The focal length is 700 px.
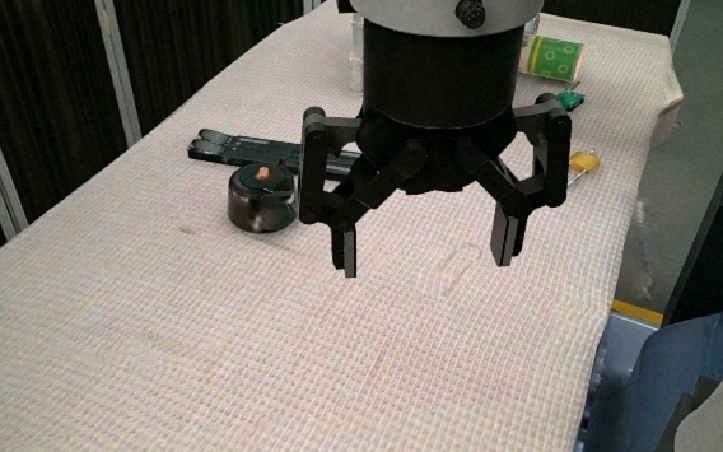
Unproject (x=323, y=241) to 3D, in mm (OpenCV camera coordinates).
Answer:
(-48, 19, 886)

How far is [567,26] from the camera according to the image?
56.73 inches

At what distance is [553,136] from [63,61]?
4.728 feet

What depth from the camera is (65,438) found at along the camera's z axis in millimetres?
654

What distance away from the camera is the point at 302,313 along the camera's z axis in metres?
0.782

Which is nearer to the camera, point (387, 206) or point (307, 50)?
point (387, 206)

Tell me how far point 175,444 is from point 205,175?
1.467ft

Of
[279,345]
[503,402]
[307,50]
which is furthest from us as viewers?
[307,50]

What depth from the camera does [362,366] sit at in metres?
0.727

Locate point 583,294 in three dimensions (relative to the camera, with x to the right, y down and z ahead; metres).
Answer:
(0.261, 0.081, 0.825)

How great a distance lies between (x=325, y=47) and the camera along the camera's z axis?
134.7 cm

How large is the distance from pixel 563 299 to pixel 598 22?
1.565 metres

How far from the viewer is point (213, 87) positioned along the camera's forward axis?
3.996ft

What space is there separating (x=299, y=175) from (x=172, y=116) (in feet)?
2.660

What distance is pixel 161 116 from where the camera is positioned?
6.239ft

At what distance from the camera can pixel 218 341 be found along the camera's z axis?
0.751 m

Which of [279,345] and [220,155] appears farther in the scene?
[220,155]
